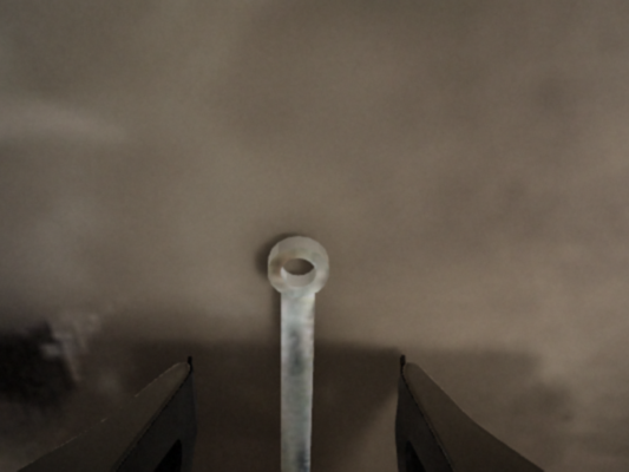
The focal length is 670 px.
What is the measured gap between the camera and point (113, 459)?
3.99 inches

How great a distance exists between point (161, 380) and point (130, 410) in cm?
1.6

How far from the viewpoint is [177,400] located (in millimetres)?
133

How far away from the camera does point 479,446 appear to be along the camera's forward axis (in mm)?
107

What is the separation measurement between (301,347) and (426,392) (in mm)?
30

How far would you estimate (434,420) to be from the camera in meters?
0.12

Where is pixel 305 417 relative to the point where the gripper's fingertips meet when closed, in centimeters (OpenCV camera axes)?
(0.2, 0.9, 0.4)

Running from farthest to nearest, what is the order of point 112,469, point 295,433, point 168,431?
point 295,433 > point 168,431 > point 112,469

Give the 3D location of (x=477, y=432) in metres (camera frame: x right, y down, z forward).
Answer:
(0.027, 0.033, 0.112)

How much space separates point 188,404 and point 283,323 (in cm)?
2.7

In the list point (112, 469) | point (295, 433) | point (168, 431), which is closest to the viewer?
point (112, 469)

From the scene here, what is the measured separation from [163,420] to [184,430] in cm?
1.8

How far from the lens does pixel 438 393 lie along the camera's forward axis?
130mm

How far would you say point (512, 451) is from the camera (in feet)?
0.34

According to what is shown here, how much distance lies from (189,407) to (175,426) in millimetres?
12

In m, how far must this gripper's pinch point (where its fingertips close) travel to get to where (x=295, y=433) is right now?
0.01

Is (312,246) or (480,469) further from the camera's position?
(312,246)

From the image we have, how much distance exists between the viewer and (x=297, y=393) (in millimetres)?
154

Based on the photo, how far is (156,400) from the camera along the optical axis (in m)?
0.13

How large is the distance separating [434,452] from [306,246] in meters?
0.04

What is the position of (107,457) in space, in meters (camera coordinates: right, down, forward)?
(-0.032, 0.034, 0.102)

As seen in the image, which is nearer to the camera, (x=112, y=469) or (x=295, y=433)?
(x=112, y=469)

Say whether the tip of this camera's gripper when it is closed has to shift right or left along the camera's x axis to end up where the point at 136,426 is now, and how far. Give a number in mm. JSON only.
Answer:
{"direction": "left", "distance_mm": 26}

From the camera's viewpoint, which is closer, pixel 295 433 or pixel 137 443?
pixel 137 443

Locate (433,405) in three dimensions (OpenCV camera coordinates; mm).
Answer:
(22, 31, 124)

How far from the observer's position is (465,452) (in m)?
0.10
